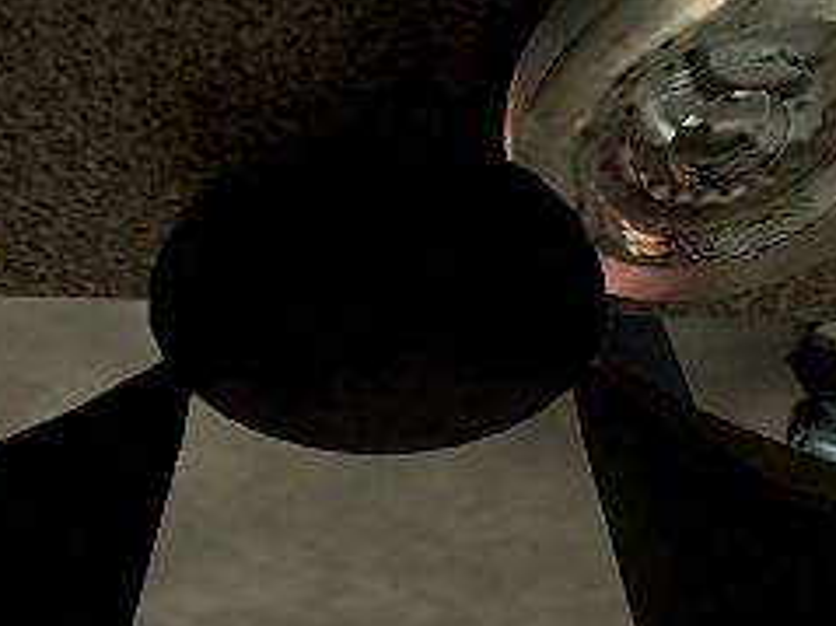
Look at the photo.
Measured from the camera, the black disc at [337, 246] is 11.5 cm away.
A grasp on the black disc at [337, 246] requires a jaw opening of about 8.5 cm.
